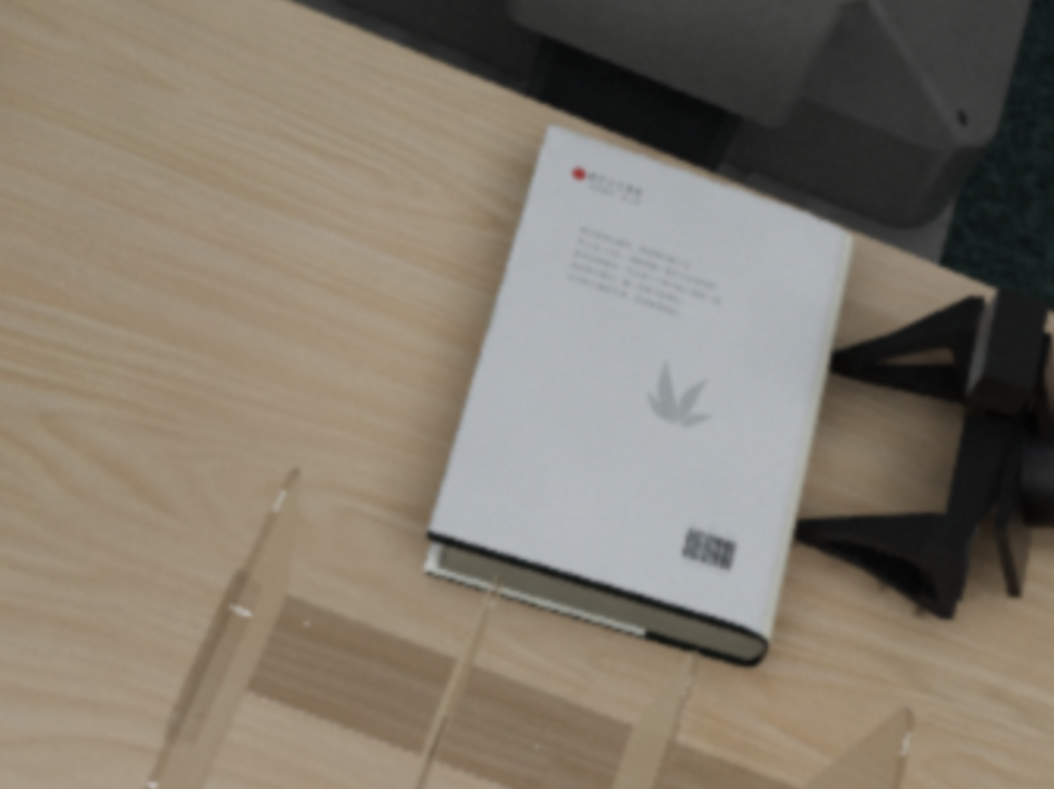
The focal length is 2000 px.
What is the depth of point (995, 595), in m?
0.925
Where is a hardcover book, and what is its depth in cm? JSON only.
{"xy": [599, 473], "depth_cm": 84.2}
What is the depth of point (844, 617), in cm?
89.8
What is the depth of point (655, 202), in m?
0.898
